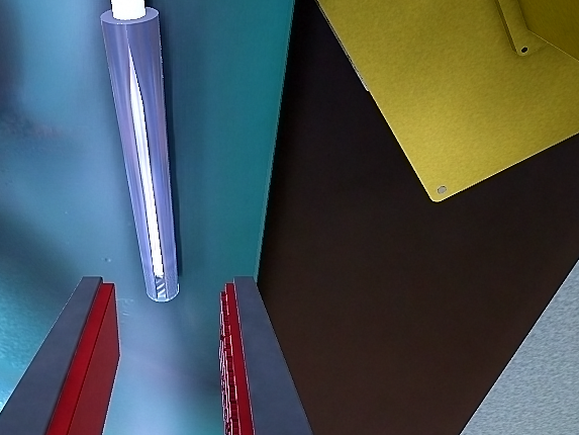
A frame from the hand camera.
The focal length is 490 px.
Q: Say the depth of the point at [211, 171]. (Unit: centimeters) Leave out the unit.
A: 17.5
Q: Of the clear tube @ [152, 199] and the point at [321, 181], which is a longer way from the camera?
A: point at [321, 181]
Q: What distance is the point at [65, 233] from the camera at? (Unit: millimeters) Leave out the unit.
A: 182
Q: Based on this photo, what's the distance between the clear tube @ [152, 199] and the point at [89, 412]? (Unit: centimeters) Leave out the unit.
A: 9.2
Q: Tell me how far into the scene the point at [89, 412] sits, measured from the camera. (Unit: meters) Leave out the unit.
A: 0.083
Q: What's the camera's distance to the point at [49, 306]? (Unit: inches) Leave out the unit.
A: 8.1
